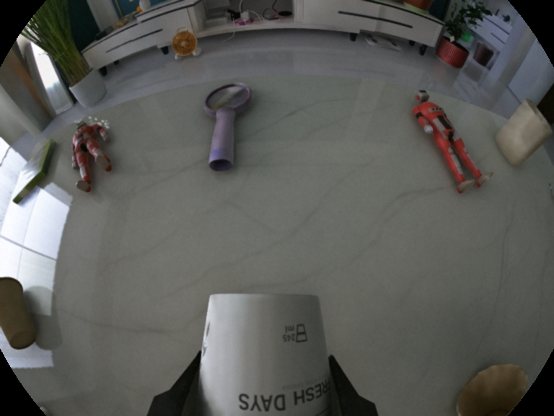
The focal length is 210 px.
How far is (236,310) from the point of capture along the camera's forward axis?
0.237 ft

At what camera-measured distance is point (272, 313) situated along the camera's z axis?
0.071 metres

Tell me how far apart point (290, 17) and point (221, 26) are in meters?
0.549

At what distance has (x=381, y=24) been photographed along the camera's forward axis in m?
1.045

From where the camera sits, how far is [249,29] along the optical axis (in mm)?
1174

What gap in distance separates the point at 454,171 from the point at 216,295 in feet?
0.865

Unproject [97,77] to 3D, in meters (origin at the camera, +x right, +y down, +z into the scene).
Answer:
(-1.296, -0.938, 0.943)

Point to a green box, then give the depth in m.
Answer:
[39, 171], 0.208 m

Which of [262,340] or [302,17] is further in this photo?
[302,17]

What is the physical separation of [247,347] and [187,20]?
183.4 centimetres

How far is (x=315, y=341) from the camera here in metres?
0.072

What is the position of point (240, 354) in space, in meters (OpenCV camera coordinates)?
(-0.013, 0.052, 0.062)

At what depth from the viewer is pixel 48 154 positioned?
23.2cm

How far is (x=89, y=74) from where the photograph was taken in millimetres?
868

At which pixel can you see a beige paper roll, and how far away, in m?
(506, 135), 0.191 m

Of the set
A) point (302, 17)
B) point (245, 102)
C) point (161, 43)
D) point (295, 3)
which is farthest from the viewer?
point (161, 43)

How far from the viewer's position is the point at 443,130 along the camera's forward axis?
0.639ft

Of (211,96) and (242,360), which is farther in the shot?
(211,96)

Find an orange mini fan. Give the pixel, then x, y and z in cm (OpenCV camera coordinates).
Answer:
[184,40], at (-64.1, -116.0, 106.1)
